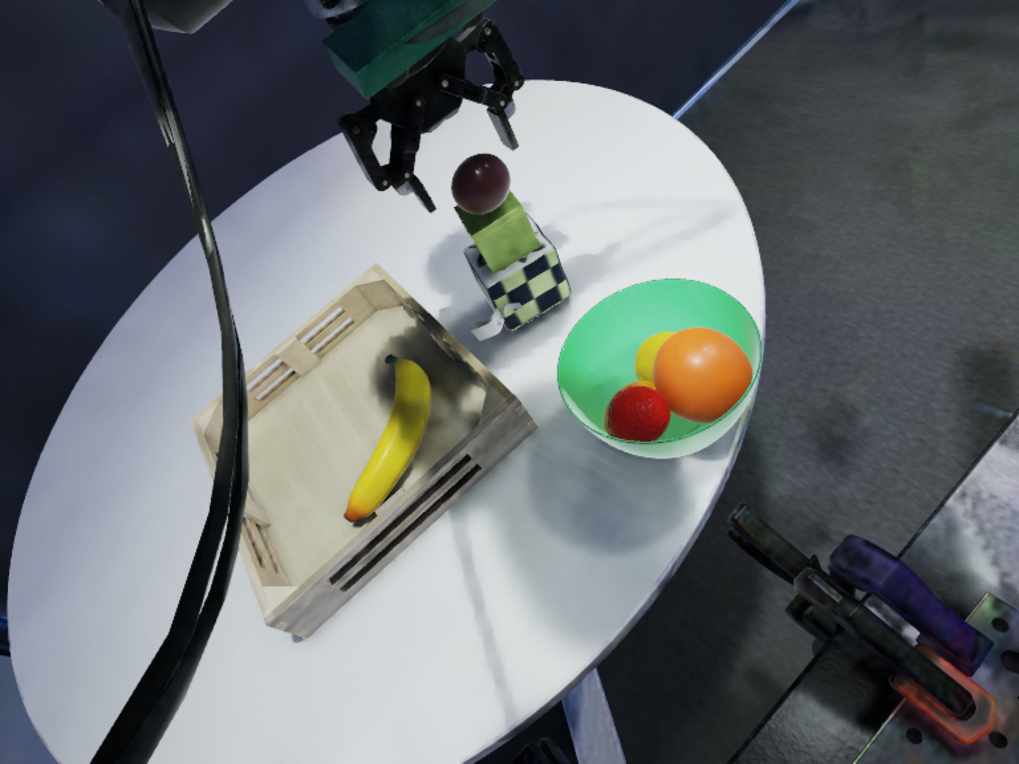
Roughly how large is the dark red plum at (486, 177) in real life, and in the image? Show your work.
True size ≈ 5.3 cm
Opposite edges: (459, 205), (502, 161)
Apparent size = √((502 − 459)² + (205 − 161)²) = 62 px
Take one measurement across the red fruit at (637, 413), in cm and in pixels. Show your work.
True size ≈ 4.4 cm
Opposite edges: (607, 413), (670, 413)
Apparent size = 670 − 607 = 63 px
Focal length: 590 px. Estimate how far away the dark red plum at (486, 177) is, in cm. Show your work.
Depth = focal length × true size / apparent size = 590 × 5.3 / 62 = 50.4 cm
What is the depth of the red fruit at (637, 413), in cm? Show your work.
Depth = focal length × true size / apparent size = 590 × 4.4 / 63 = 41.2 cm
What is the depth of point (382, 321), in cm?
71.9
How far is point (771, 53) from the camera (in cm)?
189.2
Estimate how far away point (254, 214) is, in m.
1.017
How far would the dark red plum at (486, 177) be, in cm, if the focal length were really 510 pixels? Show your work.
Depth = focal length × true size / apparent size = 510 × 5.3 / 62 = 43.6 cm
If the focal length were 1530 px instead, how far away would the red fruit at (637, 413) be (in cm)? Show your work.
Depth = focal length × true size / apparent size = 1530 × 4.4 / 63 = 106.9 cm
